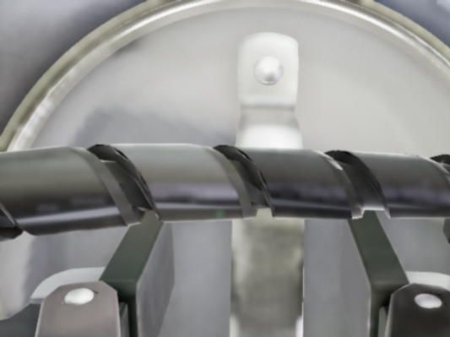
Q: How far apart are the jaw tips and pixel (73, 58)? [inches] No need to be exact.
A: 3 in
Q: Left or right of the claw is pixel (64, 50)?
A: left
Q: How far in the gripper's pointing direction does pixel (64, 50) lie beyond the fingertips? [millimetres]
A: 55 mm
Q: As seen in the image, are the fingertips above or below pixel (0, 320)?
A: above
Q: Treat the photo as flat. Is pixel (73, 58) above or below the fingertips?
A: above
